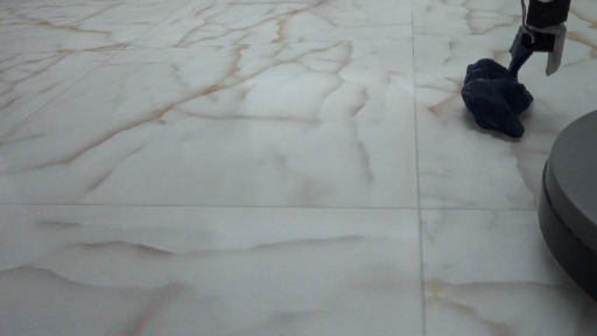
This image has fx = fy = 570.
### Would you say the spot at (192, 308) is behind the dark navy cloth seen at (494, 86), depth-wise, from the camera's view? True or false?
False.

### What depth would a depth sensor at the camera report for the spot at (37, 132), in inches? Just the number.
33.2

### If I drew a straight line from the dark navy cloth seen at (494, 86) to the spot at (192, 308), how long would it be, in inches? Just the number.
18.7

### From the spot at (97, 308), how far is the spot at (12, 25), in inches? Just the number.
50.7

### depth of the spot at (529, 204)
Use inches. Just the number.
22.2

